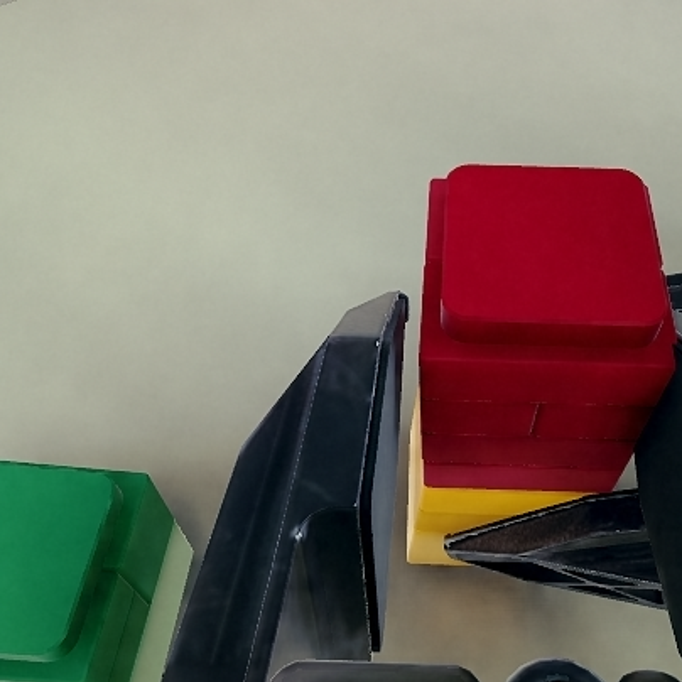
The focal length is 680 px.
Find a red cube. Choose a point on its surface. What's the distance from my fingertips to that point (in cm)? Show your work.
Where the fingertips would meet: at (527, 302), depth ~ 10.7 cm
Red cube: at (566, 405), depth ~ 8.9 cm
Ahead = object depth - fingertip depth = 8.9 - 10.7 = -1.8 cm
Right of the fingertips ~ 0.3 cm
Down from the fingertips ~ 1.5 cm
Total distance = sqrt(ahead**2 + right**2 + down**2) = sqrt((-1.8)**2 + 0.3**2 + 1.5**2) = 2.4 cm
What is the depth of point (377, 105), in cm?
23.0
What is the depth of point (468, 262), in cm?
8.3
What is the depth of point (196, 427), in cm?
15.8
